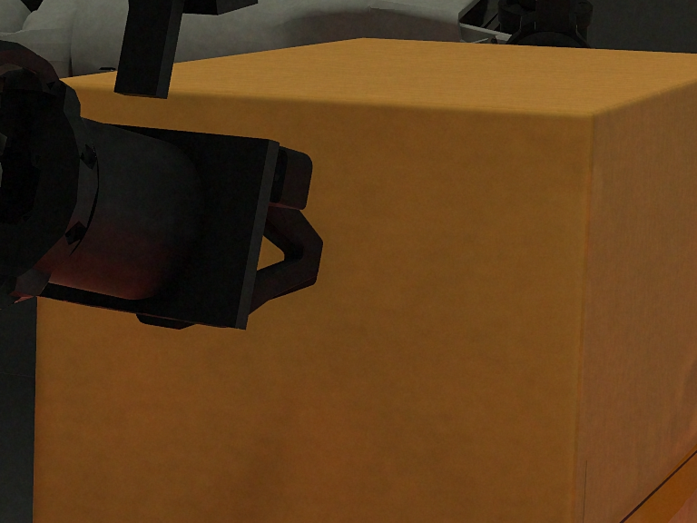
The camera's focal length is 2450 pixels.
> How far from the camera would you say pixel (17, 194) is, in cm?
approximately 82.3 centimeters
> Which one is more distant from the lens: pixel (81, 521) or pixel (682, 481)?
pixel (682, 481)
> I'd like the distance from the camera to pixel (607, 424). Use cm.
approximately 99.3 centimeters
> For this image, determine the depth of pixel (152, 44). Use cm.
approximately 84.9 centimeters
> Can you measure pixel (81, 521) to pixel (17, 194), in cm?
approximately 23.0 centimeters
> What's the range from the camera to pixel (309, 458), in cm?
approximately 97.7 centimeters
